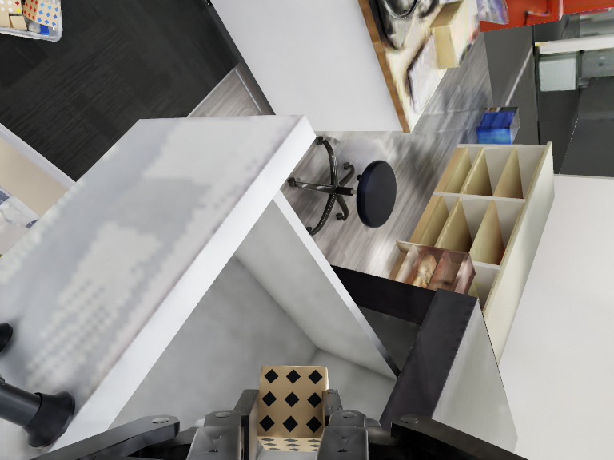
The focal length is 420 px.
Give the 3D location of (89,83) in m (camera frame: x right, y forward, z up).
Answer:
(-0.836, 1.617, 0.565)

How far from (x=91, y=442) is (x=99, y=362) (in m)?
0.05

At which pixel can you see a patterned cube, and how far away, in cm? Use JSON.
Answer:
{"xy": [278, 423], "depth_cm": 16.8}

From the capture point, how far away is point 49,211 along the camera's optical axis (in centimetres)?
27.5

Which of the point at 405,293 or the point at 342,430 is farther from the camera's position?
the point at 405,293

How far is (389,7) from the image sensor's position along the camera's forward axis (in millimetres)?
1576

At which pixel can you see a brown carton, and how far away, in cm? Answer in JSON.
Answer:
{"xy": [452, 25], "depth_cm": 178.7}

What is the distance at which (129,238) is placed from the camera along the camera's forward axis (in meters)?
0.21

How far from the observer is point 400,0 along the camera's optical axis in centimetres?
162.7

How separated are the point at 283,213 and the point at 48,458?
0.18 meters

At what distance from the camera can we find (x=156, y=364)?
34.2 cm

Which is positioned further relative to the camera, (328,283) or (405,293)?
(405,293)

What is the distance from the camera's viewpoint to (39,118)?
1505mm

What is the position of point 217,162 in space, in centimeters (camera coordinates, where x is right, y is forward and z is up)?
(-4.7, 22.1, 3.6)

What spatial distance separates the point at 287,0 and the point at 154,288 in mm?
1778

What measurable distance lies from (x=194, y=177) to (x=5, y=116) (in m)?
1.58

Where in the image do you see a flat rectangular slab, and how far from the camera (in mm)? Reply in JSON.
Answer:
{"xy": [422, 84], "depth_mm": 1847}

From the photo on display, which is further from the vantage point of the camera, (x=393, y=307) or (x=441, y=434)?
(x=393, y=307)

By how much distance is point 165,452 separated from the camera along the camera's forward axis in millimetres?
123

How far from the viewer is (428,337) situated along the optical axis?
353 millimetres
